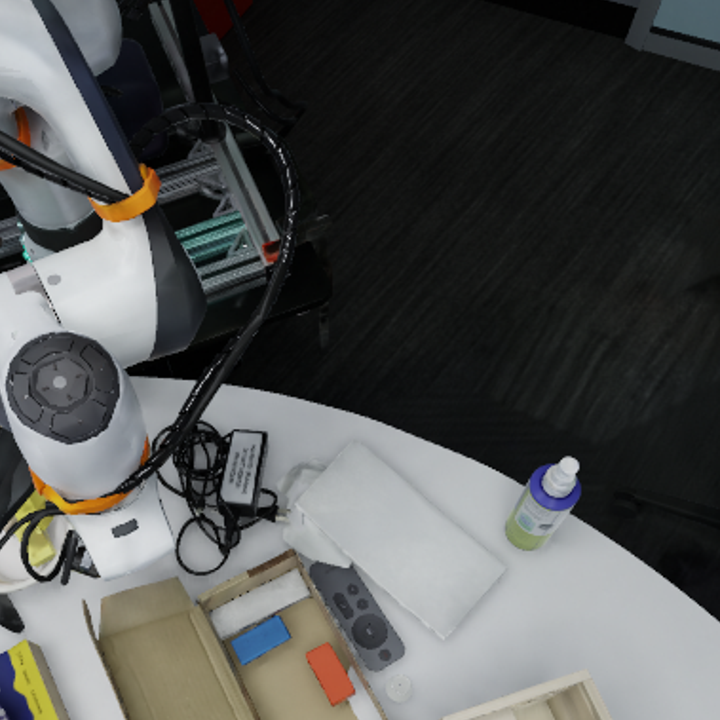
The estimated distance from the dark grey remote seen at (358, 614) to the point at (270, 244) is 51.1 cm.
Of the two, the dark grey remote seen at (358, 614) and the cardboard box seen at (175, 703), the farther is the dark grey remote.
The vector from the cardboard box seen at (175, 703) to the point at (242, 637) has a length of 10.6 cm.
